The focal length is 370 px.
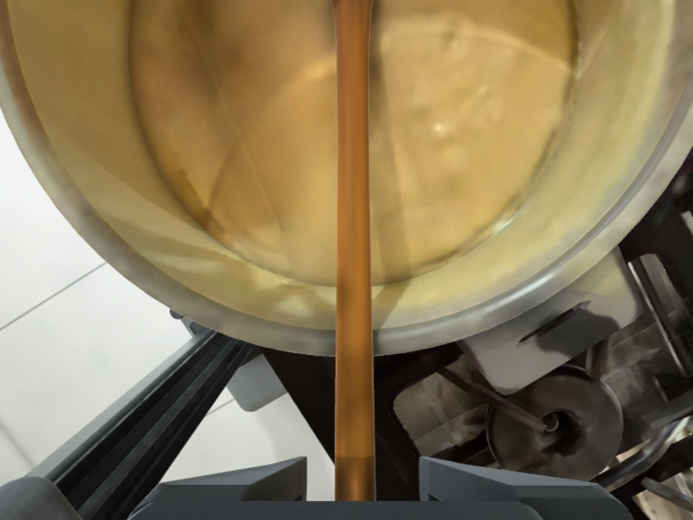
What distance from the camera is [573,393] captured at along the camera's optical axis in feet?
1.150

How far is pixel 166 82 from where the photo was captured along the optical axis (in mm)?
236

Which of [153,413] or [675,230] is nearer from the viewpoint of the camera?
[675,230]

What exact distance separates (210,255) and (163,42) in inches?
5.43

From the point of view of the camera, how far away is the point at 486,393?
310mm

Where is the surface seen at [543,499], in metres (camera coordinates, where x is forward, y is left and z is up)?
(0.064, -0.034, -0.042)

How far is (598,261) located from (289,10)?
0.225 metres

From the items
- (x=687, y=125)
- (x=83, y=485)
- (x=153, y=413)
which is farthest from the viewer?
(x=153, y=413)

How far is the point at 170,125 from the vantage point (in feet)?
0.785

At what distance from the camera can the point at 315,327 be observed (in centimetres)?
17.5

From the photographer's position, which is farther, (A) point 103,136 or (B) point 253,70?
(B) point 253,70

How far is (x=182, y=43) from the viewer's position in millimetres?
232

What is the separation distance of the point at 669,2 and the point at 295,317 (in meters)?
0.227

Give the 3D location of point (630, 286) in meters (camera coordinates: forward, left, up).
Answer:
(0.173, -0.133, -0.012)

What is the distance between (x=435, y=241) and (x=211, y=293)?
14.6 cm

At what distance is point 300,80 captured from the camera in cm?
23.5

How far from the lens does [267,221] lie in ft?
0.812

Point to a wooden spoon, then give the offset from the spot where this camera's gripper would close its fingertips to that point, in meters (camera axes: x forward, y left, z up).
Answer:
(348, 28), offset (0.073, 0.005, 0.209)
